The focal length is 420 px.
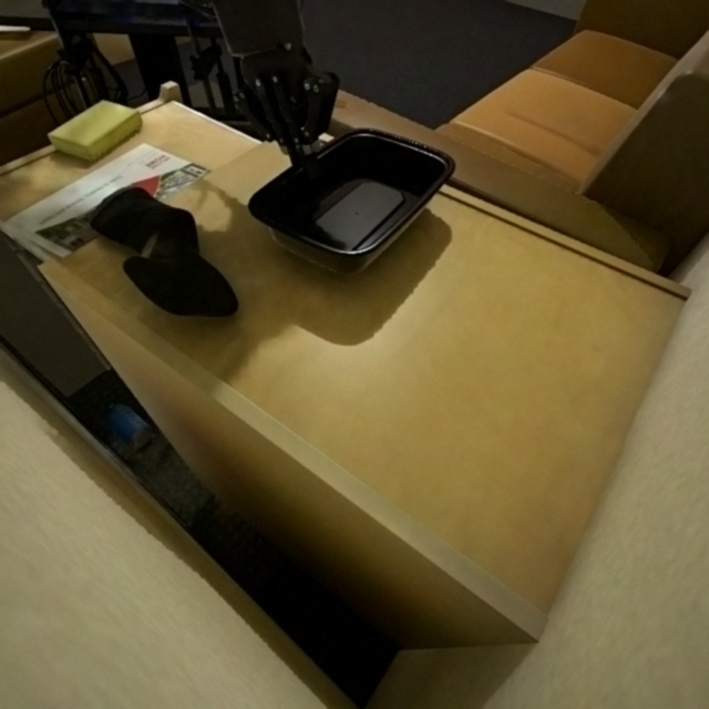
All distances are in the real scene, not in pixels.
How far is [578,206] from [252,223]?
0.456 metres

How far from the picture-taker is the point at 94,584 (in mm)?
113

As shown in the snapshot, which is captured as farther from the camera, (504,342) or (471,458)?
(504,342)

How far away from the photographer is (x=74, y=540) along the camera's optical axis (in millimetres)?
132

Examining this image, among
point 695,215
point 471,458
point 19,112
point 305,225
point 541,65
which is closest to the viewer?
point 471,458

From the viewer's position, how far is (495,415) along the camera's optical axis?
0.355 m

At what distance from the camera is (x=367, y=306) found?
0.420 m

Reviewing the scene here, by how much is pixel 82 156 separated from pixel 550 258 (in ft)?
2.109

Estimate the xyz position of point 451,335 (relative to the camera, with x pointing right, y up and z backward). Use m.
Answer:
(0.092, 0.018, -0.403)

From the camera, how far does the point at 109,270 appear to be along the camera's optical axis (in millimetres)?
433

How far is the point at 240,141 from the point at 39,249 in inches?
12.81

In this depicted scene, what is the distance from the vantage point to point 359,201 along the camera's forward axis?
496mm

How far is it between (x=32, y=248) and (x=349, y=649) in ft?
2.909

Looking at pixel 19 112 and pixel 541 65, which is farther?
pixel 541 65

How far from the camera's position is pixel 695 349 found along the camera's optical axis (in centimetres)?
32.8

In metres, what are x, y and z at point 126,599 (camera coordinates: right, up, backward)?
(-0.068, -0.073, -0.125)

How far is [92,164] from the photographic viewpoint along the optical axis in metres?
0.599
